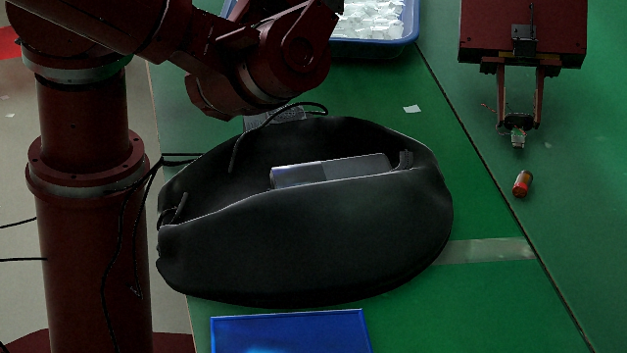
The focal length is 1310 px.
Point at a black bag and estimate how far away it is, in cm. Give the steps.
Location: (258, 232)
Edge pixels: (157, 205), (452, 205)
Size in the image = 452 - 157 = 295 px
Real size ≈ 29.8 cm
Depth = focal length * real size / size in the image = 1310 * 29.8 / 295 = 132.3 cm
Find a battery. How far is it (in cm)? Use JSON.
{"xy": [523, 188], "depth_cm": 136.6}
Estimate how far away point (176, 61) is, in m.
1.102
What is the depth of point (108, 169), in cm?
149.4
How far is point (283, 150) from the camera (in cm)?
135.4
